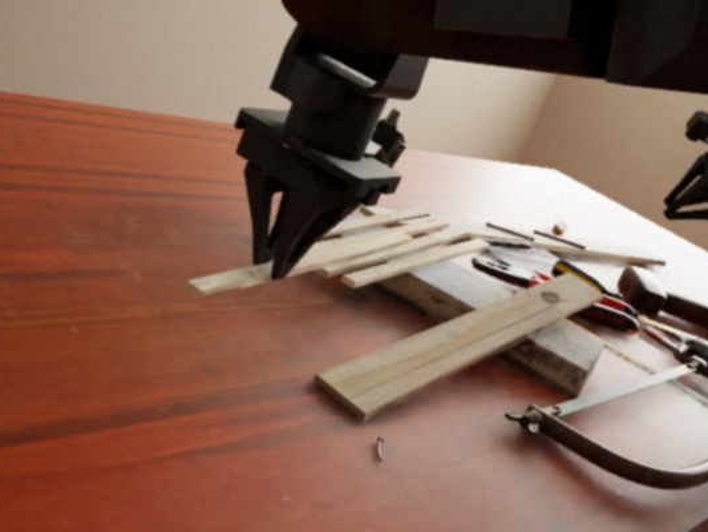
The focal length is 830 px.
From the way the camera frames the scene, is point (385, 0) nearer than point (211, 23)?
Yes

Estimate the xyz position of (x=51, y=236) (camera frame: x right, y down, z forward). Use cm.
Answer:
(-23.9, -2.4, 66.0)

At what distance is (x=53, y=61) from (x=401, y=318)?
1428 millimetres

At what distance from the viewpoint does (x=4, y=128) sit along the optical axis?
83.6 cm

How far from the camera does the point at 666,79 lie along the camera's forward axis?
0.855ft

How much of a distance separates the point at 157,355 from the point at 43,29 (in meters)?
1.502

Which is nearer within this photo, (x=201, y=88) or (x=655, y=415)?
(x=655, y=415)

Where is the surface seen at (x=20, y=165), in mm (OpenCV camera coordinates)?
(-305, -92, 766)

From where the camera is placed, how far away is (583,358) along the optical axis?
75.4 centimetres

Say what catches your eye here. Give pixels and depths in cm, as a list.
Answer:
- wooden board [437, 355]: 66.5 cm
- wooden strip [407, 262]: 79.4 cm

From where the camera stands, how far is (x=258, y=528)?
0.438 metres

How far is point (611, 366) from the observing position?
0.850 meters

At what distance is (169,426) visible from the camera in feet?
1.607

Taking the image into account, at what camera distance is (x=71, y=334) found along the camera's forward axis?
541mm

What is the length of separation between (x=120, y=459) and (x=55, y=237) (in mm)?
271

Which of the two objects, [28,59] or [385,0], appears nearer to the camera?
[385,0]

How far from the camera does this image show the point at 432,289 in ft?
2.562

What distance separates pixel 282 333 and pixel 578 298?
34.2cm
